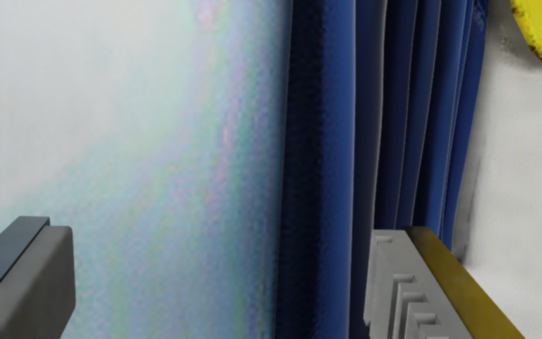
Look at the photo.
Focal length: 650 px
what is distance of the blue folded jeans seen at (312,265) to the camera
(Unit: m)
0.145m
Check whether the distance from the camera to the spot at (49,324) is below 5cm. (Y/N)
N
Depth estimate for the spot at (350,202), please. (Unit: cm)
15.6cm
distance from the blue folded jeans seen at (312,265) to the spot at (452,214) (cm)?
17.8cm
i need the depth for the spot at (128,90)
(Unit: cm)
12.5cm
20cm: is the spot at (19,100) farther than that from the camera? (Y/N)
N
